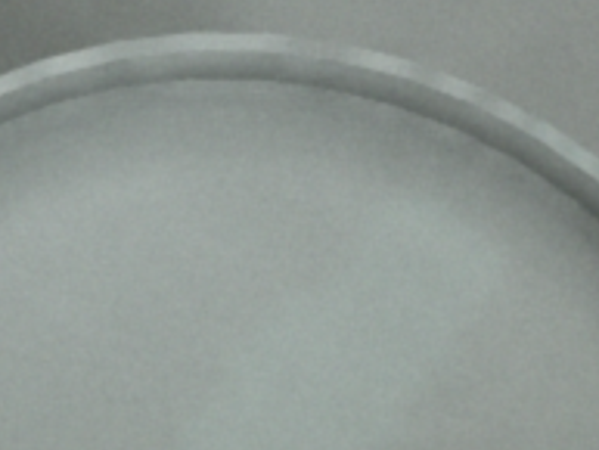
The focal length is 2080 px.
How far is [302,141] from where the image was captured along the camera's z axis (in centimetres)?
11.2

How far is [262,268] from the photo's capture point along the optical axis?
109mm

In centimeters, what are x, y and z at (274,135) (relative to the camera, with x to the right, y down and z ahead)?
(-0.1, -0.5, 11.2)

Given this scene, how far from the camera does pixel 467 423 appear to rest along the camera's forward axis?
0.108m

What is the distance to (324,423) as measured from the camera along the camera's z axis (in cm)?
10.7

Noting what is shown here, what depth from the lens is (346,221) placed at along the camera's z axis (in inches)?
4.35

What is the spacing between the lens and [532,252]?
111 millimetres

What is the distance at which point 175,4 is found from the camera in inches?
7.71

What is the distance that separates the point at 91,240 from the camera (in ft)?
0.357

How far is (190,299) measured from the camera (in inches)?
4.27
